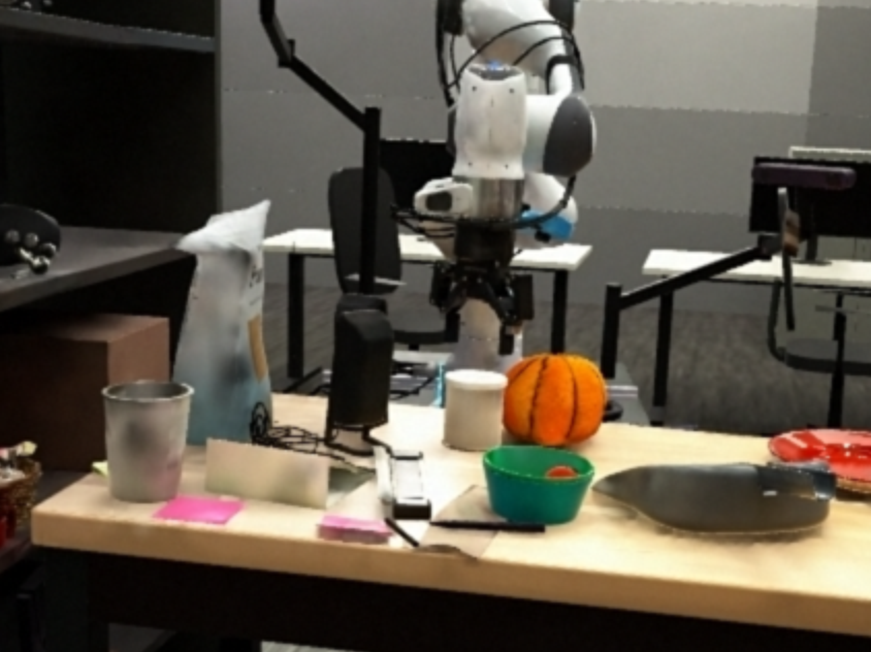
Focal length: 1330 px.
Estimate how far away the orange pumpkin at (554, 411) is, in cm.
172.5
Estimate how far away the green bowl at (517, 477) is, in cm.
138.1
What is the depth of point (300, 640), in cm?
134.7
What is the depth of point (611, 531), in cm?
138.7
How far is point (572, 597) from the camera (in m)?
1.282
